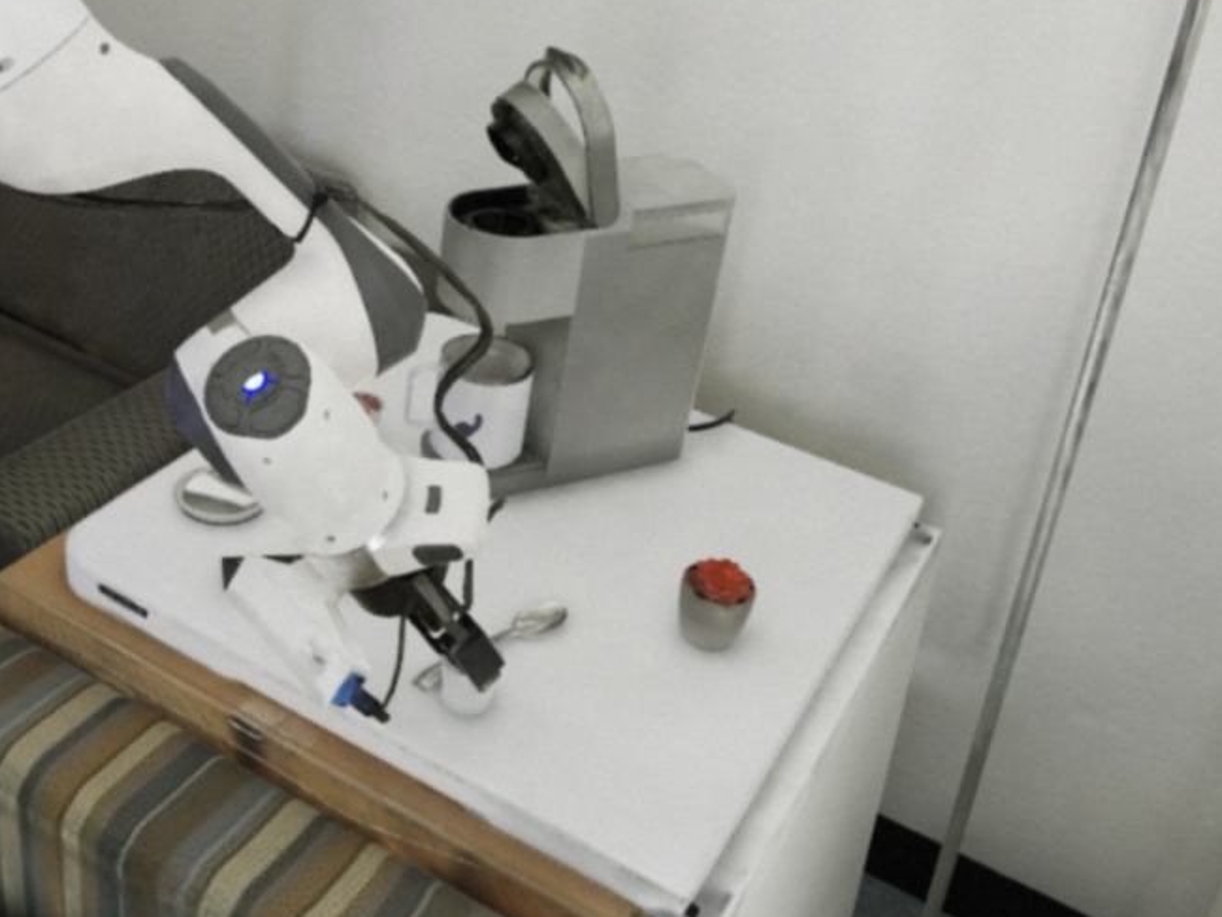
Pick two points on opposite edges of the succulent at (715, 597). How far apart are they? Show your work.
Physical size ≈ 7.9 cm
Endpoints: (702, 651), (725, 559)
Size in pixels = √((725 − 702)² + (651 − 559)²) = 95 px
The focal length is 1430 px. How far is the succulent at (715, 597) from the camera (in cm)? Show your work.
Depth = focal length × physical size / size in pixels = 1430 × 7.9 / 95 = 118.9 cm
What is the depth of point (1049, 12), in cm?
138.6
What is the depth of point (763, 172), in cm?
160.8
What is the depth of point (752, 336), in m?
1.688
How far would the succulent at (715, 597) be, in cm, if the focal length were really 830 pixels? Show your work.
Depth = focal length × physical size / size in pixels = 830 × 7.9 / 95 = 69.0 cm
